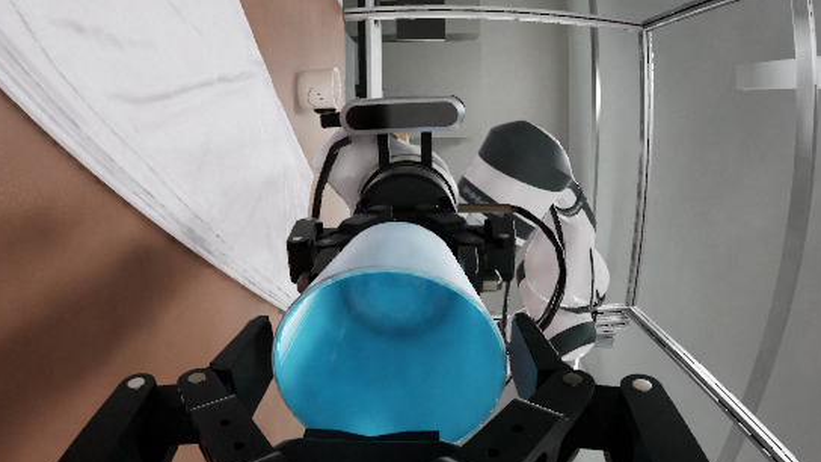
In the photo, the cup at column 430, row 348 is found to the right of the gripper.
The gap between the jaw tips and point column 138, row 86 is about 0.32m.
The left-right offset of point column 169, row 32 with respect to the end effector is 0.24m left.
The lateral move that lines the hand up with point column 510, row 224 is 0.06m right.
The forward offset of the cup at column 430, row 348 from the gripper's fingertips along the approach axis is 0.02m.
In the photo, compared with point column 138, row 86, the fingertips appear lower.
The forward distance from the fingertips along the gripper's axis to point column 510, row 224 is 0.10m.
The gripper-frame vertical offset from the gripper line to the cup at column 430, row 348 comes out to 0.02m down.
